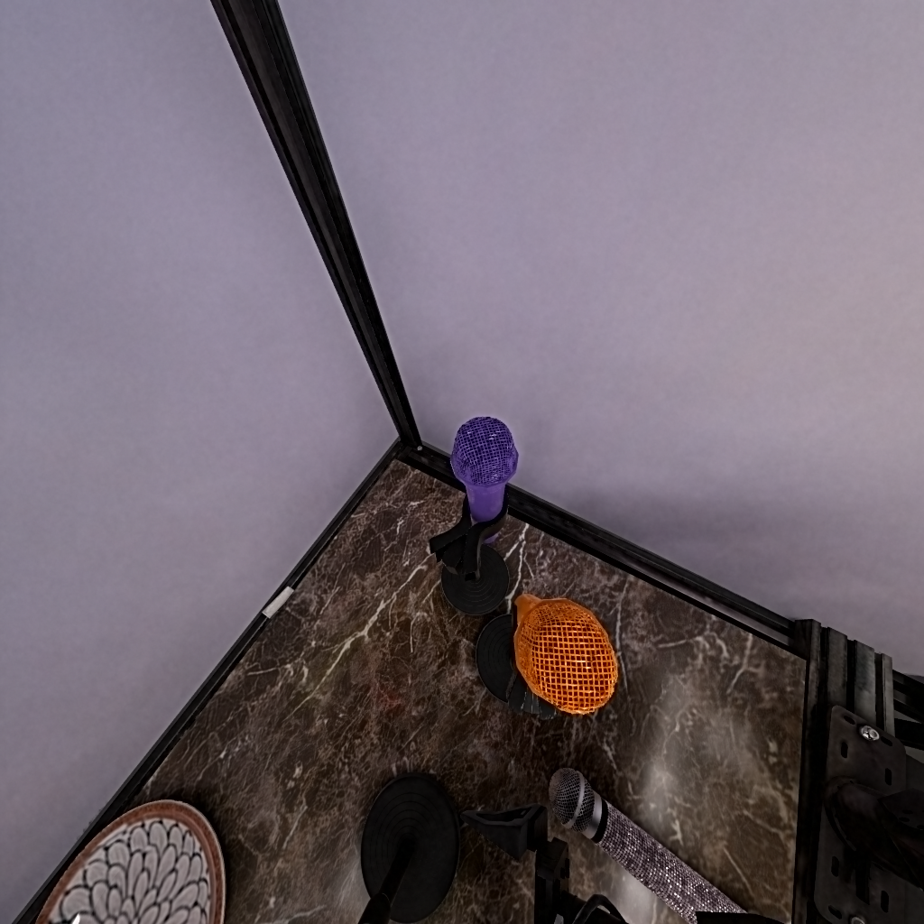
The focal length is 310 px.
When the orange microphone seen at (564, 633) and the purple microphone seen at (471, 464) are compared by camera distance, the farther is the purple microphone.
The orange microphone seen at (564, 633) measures 50 millimeters across.
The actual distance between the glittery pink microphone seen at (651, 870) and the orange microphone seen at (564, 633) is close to 407 millimeters.
